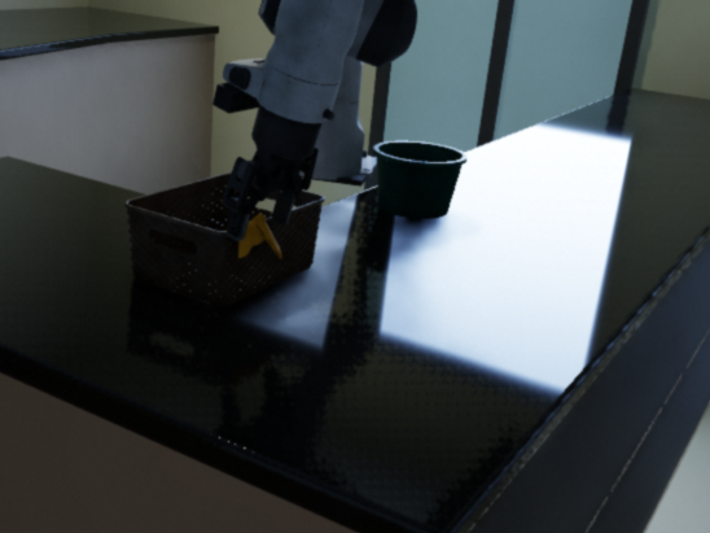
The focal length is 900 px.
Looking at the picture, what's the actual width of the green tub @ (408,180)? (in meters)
0.14 meters
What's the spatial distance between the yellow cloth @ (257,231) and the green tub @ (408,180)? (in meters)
0.49 meters
